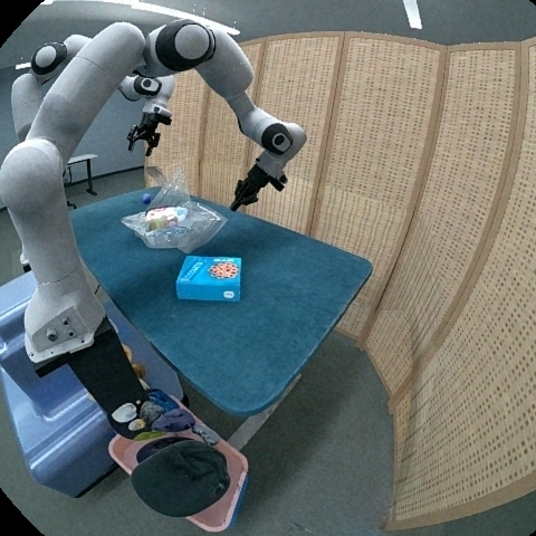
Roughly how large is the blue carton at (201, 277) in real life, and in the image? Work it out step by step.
Physical size ≈ 15.4 cm
Edges: (177, 277), (240, 279)
Size in pixels = √((240 - 177)² + (279 - 277)²) = 63 px
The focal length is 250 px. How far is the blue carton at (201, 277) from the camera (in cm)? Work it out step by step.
Distance from the camera = focal length × physical size / size in pixels = 250 × 15.4 / 63 = 61.1 cm
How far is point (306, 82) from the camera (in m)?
1.003
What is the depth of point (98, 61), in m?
0.205
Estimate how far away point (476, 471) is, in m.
0.362
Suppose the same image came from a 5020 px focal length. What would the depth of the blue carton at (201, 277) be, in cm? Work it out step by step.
Distance from the camera = focal length × physical size / size in pixels = 5020 × 15.4 / 63 = 1227.1 cm
